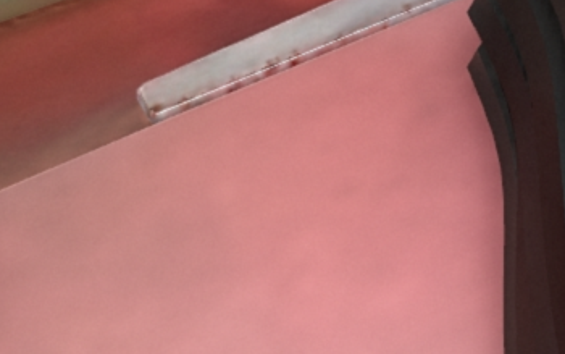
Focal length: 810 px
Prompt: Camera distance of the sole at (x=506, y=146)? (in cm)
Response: 12.1

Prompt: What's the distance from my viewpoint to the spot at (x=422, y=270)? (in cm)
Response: 12.0

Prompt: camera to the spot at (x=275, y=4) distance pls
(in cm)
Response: 15.2

